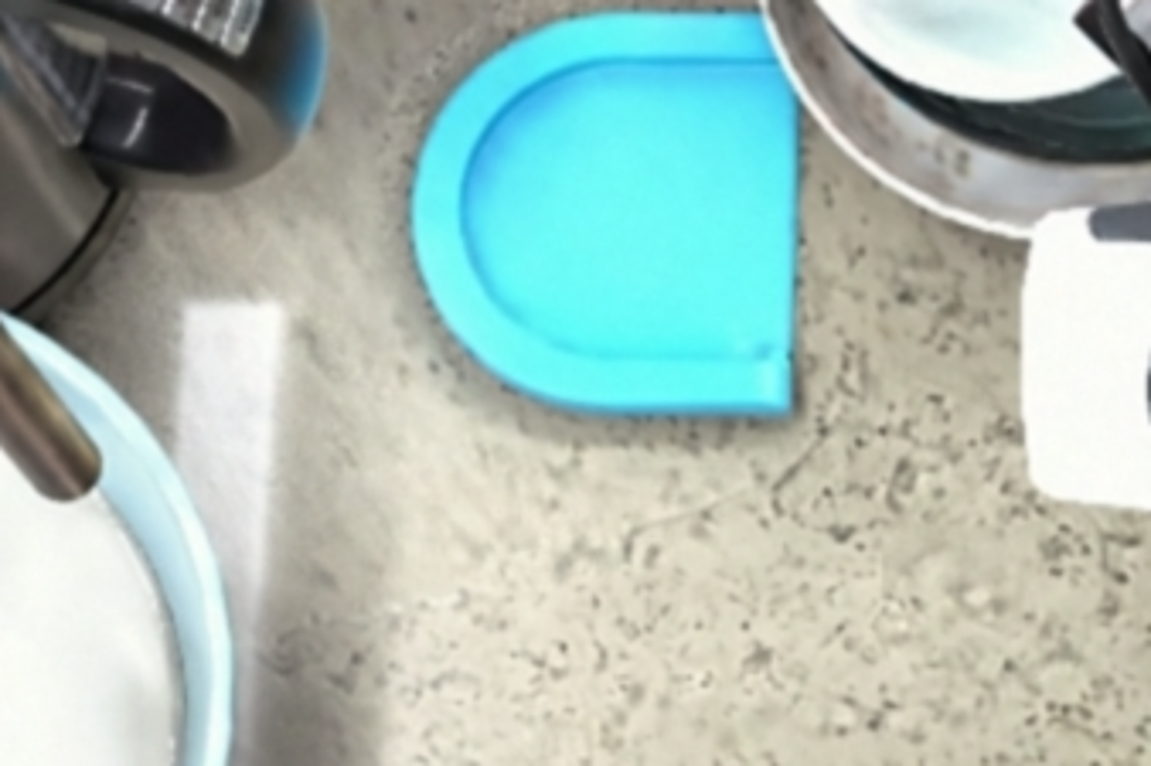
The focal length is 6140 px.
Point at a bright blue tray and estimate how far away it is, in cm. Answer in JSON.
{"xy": [621, 134], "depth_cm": 166.1}
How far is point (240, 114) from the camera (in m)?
1.521
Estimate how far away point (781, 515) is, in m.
1.634
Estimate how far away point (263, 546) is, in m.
1.631
